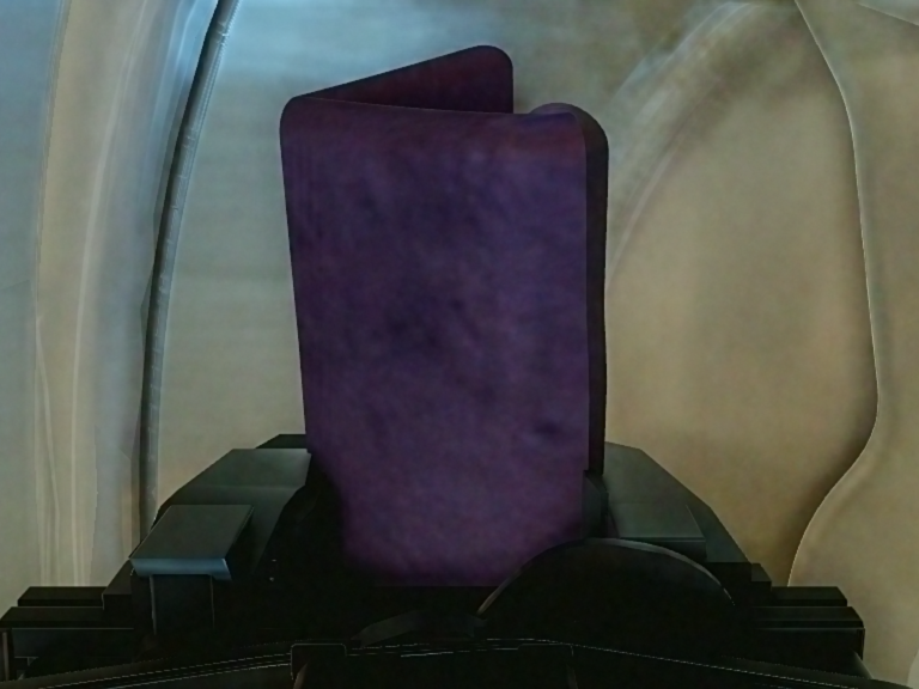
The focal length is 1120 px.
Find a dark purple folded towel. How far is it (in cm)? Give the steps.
Position in the image: (420, 412)
Opposite edges: (298, 332), (604, 305)
Span in the image = sqrt((604 - 298)^2 + (332 - 305)^2) = 307 px
True span: about 4.1 cm
Depth = focal length * true span / span in the image = 1120 * 4.1 / 307 = 15.0 cm
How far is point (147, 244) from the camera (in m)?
0.172
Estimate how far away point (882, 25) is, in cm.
14.7
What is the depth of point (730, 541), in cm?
12.7
